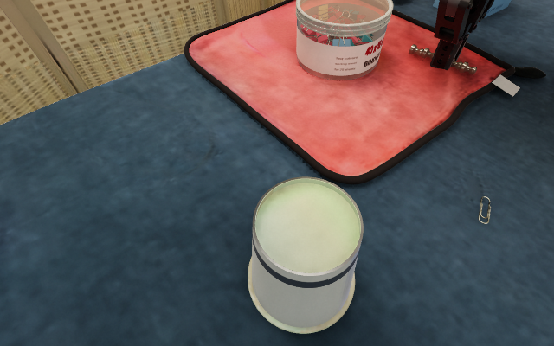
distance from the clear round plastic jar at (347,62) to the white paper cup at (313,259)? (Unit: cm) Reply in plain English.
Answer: They're about 25.6 cm apart.
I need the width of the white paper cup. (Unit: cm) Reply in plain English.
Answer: About 5.3 cm.
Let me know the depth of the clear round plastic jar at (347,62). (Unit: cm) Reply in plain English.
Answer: I'd say 32.9 cm.
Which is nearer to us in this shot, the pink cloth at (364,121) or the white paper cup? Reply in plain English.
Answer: Should be the white paper cup.
